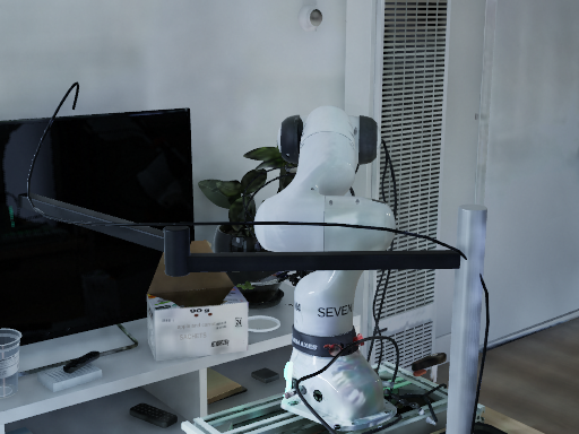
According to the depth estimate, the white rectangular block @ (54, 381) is 2.09 m from the camera.
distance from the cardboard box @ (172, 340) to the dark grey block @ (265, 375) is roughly 0.46 m
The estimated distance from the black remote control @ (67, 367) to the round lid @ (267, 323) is 0.62 m.
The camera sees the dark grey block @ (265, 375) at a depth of 2.63 m.
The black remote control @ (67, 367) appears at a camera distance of 2.13 m.
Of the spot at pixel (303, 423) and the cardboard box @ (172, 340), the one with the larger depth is the cardboard box @ (172, 340).
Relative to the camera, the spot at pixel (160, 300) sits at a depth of 2.30 m.
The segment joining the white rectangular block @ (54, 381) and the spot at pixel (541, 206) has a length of 2.59 m.
